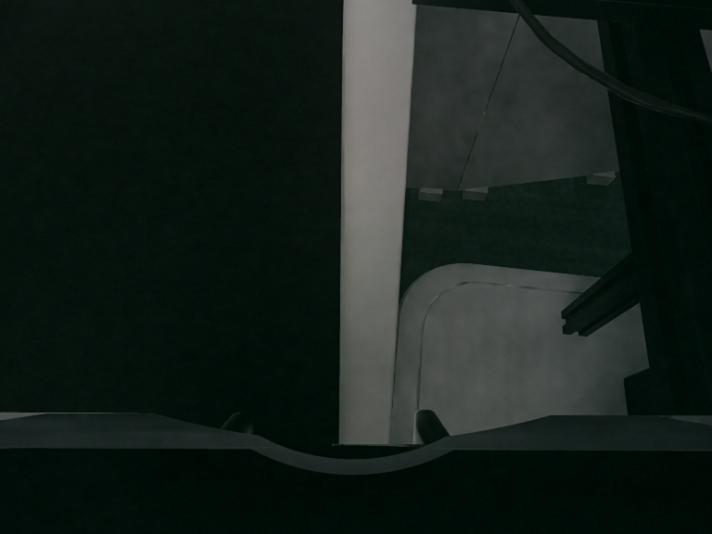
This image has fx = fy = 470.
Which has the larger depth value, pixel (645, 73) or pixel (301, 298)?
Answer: pixel (645, 73)
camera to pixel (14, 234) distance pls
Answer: 7.0 inches
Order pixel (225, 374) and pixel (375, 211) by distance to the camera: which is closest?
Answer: pixel (225, 374)
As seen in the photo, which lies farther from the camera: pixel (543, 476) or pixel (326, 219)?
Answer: pixel (326, 219)
